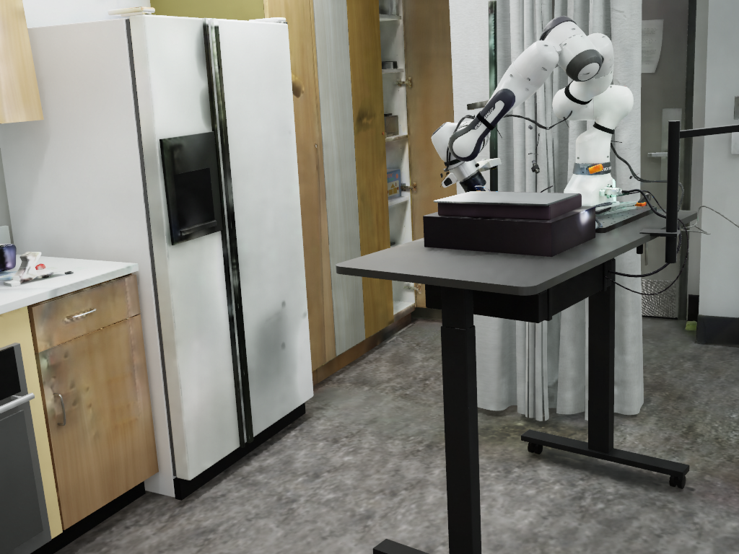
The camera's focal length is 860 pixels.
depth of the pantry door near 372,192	4.44 metres
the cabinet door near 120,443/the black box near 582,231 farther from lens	The cabinet door
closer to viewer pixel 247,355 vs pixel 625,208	Pixel 625,208
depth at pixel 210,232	3.06 metres
